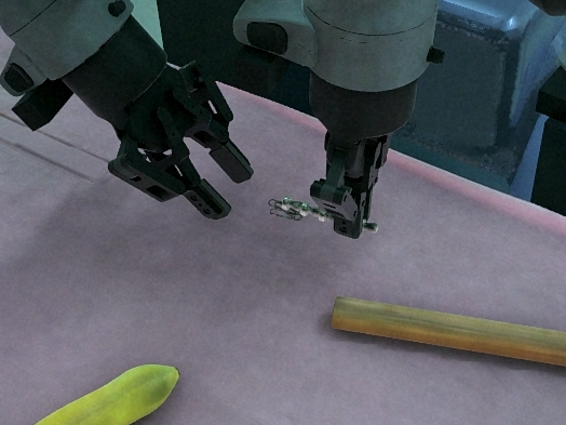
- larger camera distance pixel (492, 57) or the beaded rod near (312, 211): Pixel (492, 57)
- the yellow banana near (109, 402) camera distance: 0.740 m
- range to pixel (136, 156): 0.809 m
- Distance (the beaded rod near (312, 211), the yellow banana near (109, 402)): 0.220 m
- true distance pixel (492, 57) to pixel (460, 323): 0.384 m
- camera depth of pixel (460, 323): 0.785 m
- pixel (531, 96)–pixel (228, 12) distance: 0.352 m
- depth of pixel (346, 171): 0.748 m
